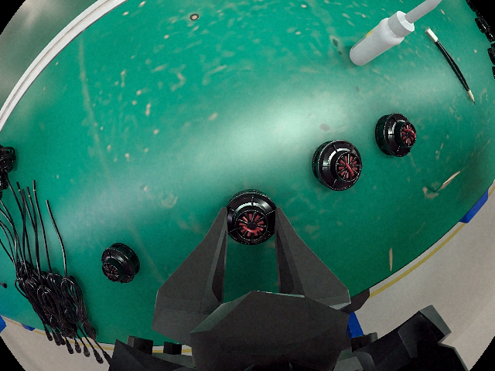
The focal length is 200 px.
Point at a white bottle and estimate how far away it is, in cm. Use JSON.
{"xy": [363, 49], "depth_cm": 11.3}
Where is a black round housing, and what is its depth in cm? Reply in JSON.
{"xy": [249, 217], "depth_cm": 12.4}
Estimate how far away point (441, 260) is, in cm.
103.8
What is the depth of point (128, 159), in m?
0.15
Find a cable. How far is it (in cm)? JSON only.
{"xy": [81, 308], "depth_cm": 16.2}
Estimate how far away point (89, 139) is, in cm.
14.3
